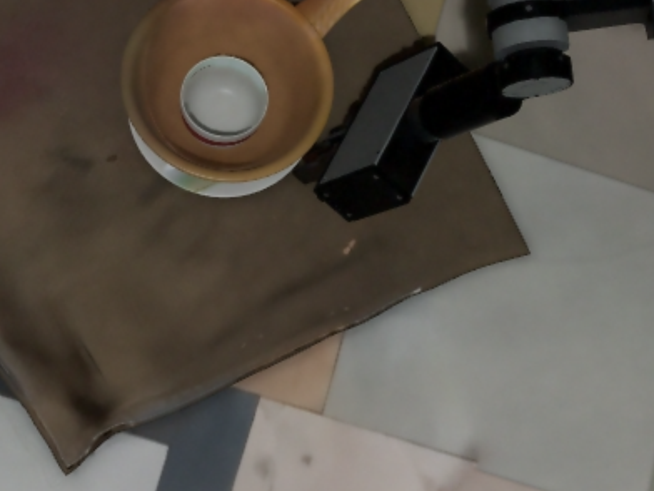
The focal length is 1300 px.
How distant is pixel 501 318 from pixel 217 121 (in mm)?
318

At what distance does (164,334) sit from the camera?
115.8 centimetres

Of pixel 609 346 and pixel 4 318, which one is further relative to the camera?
pixel 609 346

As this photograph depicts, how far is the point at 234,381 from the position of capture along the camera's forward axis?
3.786 feet

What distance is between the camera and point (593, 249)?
1.232 meters

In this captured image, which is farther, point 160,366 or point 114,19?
point 114,19

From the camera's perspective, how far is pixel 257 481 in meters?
1.144

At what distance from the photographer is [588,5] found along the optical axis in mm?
935

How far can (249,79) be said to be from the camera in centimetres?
118.0

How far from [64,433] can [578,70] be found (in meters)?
0.596

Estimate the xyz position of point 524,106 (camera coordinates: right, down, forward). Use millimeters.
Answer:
(191, -135, 1257)

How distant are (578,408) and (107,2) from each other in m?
0.577

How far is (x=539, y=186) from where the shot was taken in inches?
48.83

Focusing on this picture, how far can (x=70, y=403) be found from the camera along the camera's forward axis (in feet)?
3.669

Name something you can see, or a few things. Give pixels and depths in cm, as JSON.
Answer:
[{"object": "small white bowl", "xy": [229, 107], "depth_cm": 119.7}]

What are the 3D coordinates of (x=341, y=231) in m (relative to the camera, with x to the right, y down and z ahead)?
(0.013, -0.013, 1.197)

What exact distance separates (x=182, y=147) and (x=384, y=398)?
289 millimetres
